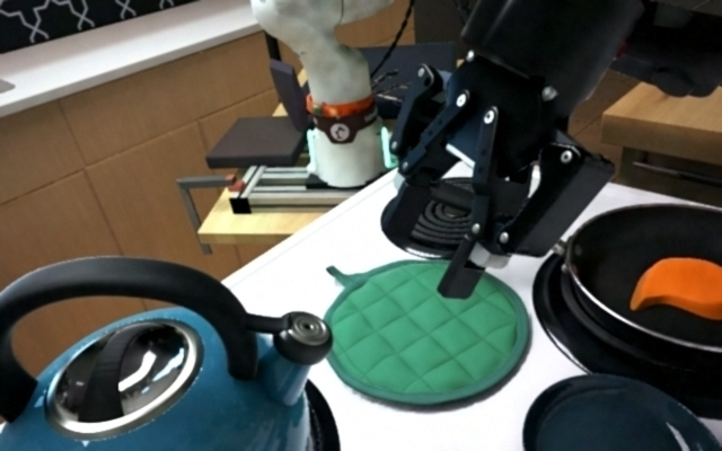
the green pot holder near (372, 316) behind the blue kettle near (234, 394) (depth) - 0.20 meters
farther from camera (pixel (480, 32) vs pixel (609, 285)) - Pixel (609, 285)
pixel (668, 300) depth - 0.46 meters
